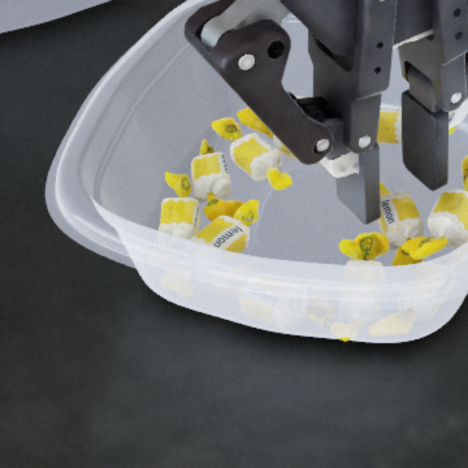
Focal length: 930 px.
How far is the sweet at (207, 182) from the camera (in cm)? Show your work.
Real size ≈ 1.5 cm
Opposite edges: (193, 188), (228, 174)
Size in pixels = √((228 - 193)² + (188 - 174)²) = 38 px
Distance from the camera = focal length · real size / size in pixels = 930 · 1.5 / 38 = 36.7 cm
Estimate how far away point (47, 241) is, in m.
0.373
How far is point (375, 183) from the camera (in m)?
0.341
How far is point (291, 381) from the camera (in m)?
0.320
